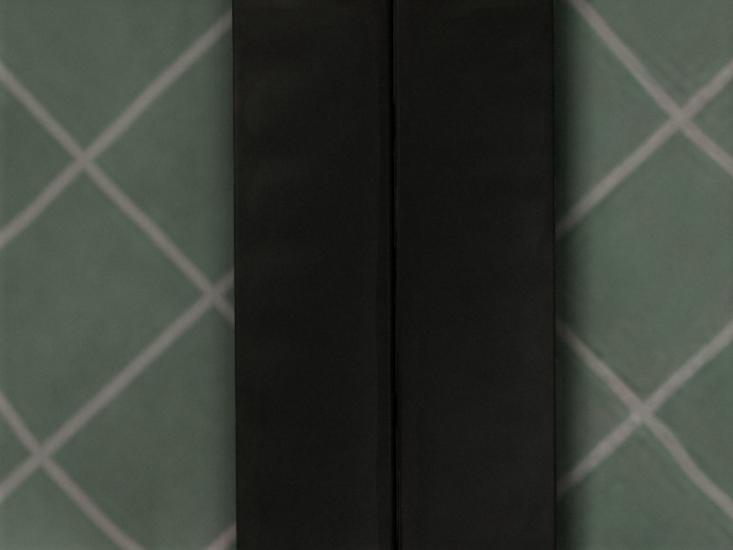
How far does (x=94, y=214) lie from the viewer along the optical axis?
6.46 inches

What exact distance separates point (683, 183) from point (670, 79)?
0.84 inches

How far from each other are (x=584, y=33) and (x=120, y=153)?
0.322ft

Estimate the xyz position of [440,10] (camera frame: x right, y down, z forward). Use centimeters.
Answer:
(1.4, -4.9, 14.6)

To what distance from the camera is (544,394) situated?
0.479ft

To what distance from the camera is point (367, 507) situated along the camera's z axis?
0.15 meters

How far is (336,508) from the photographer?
14.7cm

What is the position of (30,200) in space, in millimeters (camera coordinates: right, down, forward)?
(-70, -15, 164)

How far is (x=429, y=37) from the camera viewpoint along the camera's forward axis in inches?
5.74

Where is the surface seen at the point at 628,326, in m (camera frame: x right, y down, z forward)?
(0.053, 0.010, 0.161)

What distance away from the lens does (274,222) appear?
147 mm

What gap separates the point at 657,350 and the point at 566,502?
0.04 meters

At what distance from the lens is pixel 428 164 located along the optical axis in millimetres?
146

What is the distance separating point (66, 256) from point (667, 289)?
124mm

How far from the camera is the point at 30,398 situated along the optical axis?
0.16 meters

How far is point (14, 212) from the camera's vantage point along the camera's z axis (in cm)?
16.4

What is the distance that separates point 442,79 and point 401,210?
0.99 inches

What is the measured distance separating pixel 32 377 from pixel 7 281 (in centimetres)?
2.1
